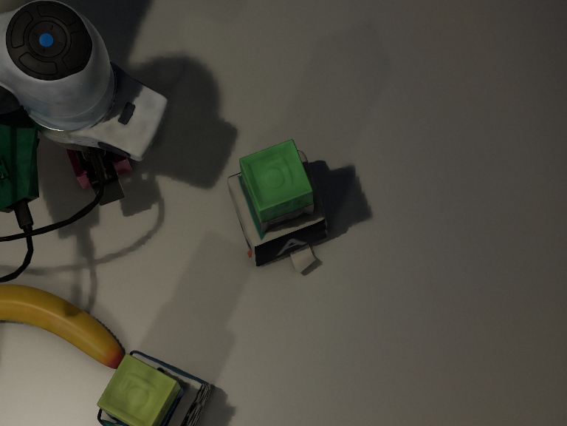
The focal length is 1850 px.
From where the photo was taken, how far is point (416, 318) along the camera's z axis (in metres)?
1.860

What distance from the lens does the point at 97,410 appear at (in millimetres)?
1848

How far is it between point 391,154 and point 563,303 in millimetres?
231

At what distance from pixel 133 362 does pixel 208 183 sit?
0.281 metres

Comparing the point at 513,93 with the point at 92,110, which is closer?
the point at 92,110

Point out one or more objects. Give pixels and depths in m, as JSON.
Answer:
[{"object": "lime green block", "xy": [144, 384], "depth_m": 1.670}, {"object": "grey block", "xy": [277, 222], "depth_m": 1.796}, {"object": "yellow banana", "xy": [56, 308], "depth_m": 1.834}, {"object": "blue block", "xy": [180, 395], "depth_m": 1.756}, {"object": "soft block", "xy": [294, 236], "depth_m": 1.811}]

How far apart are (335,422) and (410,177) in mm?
262

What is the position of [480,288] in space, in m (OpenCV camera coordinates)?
(0.199, 0.076, 1.865)

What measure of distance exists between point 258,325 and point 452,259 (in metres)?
0.208

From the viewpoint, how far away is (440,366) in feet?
6.070

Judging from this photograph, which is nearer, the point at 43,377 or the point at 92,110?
the point at 92,110

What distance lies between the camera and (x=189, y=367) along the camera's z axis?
1855 mm

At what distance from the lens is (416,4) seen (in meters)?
1.927

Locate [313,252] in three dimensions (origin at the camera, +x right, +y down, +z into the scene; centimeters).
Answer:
(3.0, 4.0, 187.6)

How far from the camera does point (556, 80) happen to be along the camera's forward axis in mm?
1908

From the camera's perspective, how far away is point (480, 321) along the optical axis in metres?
1.858

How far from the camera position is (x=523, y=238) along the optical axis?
187.5 centimetres

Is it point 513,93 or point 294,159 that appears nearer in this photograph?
point 294,159
